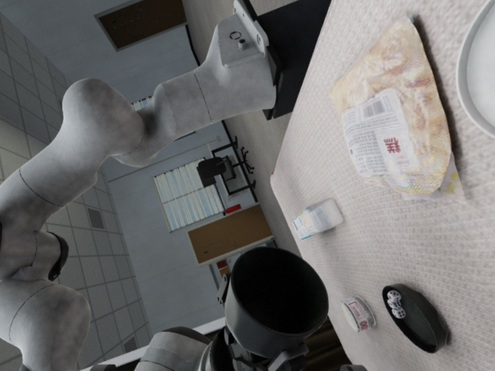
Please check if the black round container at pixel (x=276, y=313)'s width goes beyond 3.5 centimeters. Yes.
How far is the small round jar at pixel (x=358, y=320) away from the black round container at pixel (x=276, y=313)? 30.2 centimeters.
